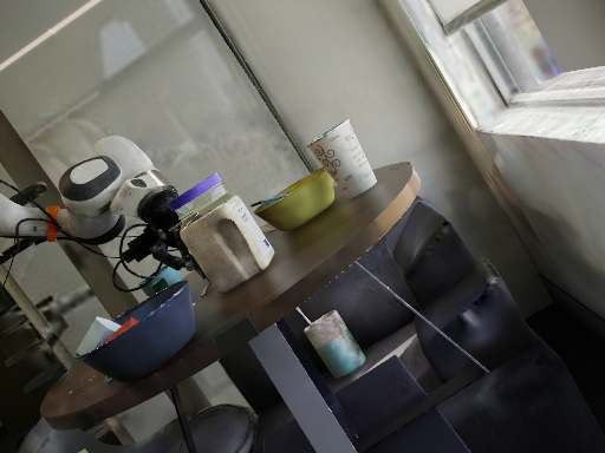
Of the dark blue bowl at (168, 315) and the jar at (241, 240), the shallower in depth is the dark blue bowl.
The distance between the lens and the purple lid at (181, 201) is 95.4 centimetres.
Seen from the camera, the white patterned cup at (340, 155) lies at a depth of 108.4 centimetres.
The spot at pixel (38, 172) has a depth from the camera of 263.3 centimetres.
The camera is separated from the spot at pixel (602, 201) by 142.8 centimetres.
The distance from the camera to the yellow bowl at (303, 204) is 113.6 centimetres.
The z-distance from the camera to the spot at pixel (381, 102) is 255.0 centimetres.
